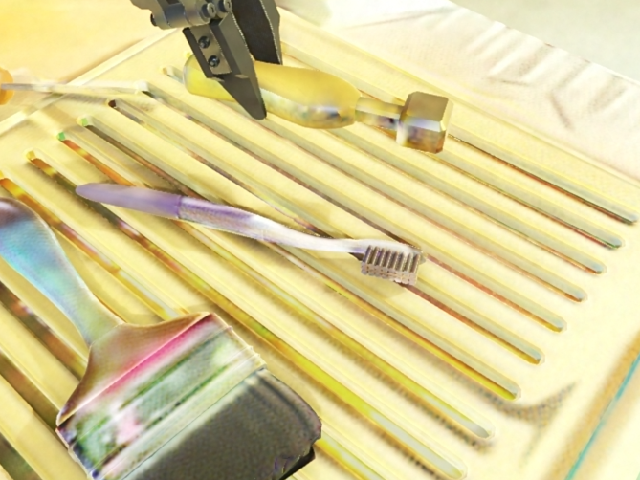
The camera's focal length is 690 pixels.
Operator: Measure the hammer at pixel x=300, y=86 to the point at x=98, y=206, straight line. In metres, please. Roughly is fine.
Robot: Roughly 0.14 m.
Operator: Can you tell how far the hammer at pixel x=300, y=86 is from the camera? In metres, please. Roughly is fine.
Robot: Around 0.34 m.
Operator: Which is closest to the camera between the point at x=338, y=134 and the paint brush at pixel x=210, y=446?
Robot: The paint brush at pixel x=210, y=446 is in front.
Operator: How far from the camera would you say the point at x=515, y=220 is? In metres, please. Roughly is fine.
Robot: The point at x=515, y=220 sits about 0.35 m away.
Operator: Give the depth of the point at x=459, y=411 relative to the camera. In metres, please. Roughly is fine.
Robot: It's 0.29 m away.
Operator: What depth would a depth sensor at the camera report for the point at x=540, y=271? In metres, please. Roughly is fine.
Robot: The camera is 0.33 m from the point at x=540, y=271.
Operator: Estimate the distance from the camera to the point at x=158, y=54. In metres, please. Roughly is fine.
Robot: It's roughly 0.45 m from the lens.
